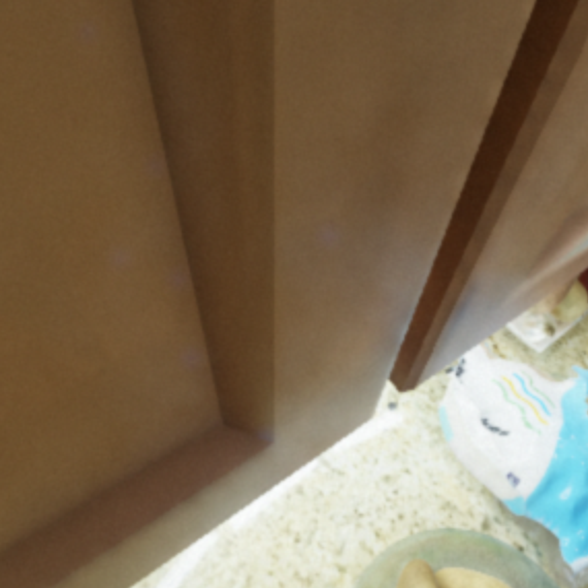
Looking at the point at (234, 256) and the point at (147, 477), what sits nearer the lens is the point at (234, 256).
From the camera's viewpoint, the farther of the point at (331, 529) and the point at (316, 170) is the point at (331, 529).
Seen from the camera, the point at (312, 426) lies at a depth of 5.6in.
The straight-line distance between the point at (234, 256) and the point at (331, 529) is 25.0in.
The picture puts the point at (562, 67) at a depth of 3.2in.
